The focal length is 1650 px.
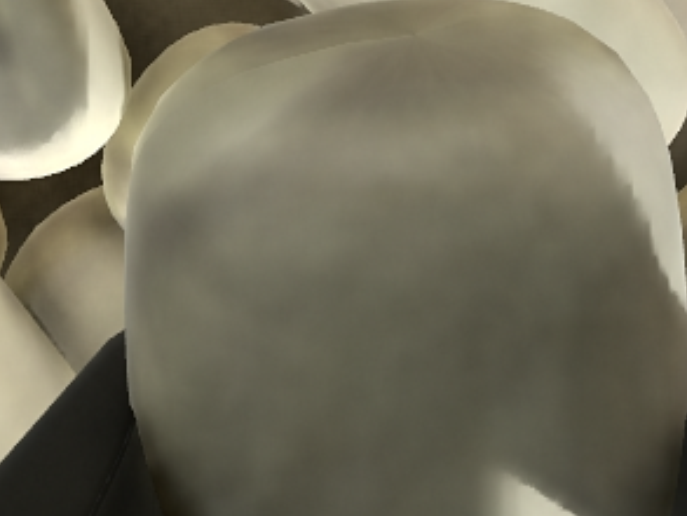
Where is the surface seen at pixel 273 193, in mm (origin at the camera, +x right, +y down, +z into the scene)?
(-3, -3, 70)

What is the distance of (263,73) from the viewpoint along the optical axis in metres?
0.07

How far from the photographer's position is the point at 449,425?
75mm

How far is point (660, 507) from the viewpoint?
8.5 cm

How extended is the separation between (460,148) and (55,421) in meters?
0.03

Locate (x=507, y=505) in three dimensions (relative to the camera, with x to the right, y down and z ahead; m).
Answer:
(0.008, 0.012, 0.078)

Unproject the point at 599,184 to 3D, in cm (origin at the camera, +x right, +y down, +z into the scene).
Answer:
(1.1, -0.3, 7.1)

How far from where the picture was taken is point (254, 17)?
17.3cm

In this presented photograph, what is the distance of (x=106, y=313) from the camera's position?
6.68 inches

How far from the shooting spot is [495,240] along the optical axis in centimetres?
7.0

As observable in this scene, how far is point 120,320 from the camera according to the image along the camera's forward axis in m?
0.17

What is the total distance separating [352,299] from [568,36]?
1.6 centimetres

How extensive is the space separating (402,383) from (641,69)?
83 mm

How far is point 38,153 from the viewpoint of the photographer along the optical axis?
15.7 cm

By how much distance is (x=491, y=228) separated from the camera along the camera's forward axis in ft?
0.23
